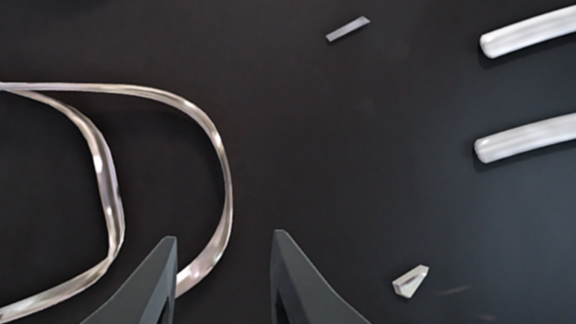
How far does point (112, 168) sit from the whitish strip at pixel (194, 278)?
5.4cm
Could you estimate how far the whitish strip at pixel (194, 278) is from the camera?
16.7cm
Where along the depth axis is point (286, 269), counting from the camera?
9.1cm
